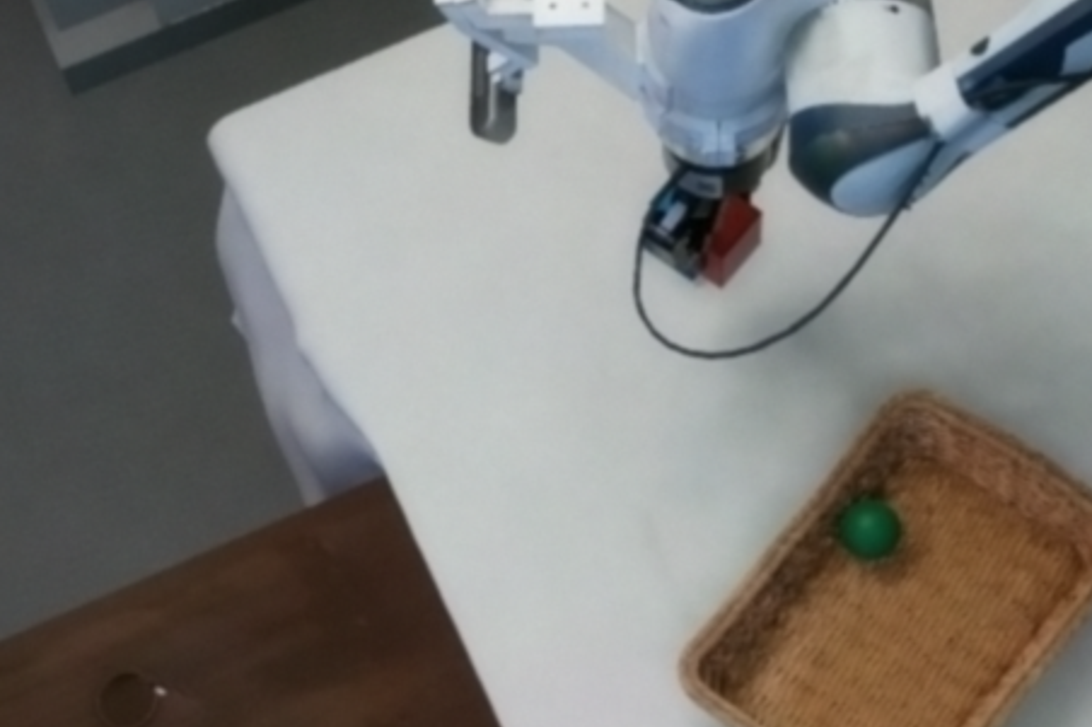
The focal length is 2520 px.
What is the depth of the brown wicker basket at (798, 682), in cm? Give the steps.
Real size ≈ 20.3 cm
Edge pixels: (792, 518), (1024, 695)
Size in pixels = √((1024 - 792)² + (695 - 518)²) = 292 px
Distance from the camera = focal length × real size / size in pixels = 2520 × 20.3 / 292 = 175.2 cm
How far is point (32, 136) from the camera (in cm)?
294.6
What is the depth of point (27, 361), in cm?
281.9
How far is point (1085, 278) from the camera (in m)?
1.937
